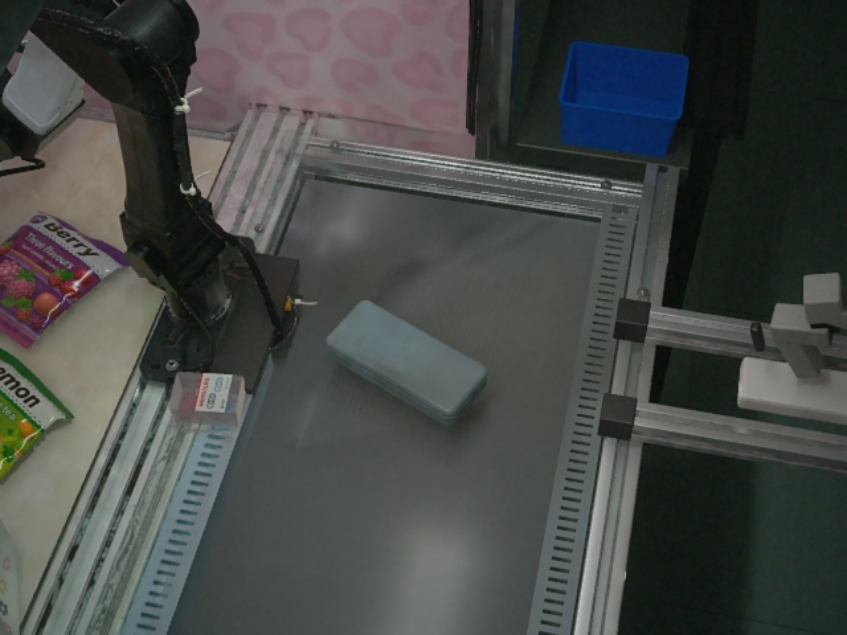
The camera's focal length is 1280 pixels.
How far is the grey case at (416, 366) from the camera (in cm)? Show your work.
Physical size ≈ 16.6 cm
Endpoints: (340, 322), (473, 400)
Size in pixels = √((473 - 340)² + (400 - 322)²) = 154 px
Depth = focal length × physical size / size in pixels = 1280 × 16.6 / 154 = 138.0 cm
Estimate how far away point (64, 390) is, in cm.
134.2
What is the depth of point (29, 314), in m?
1.38
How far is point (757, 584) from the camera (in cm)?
201.7
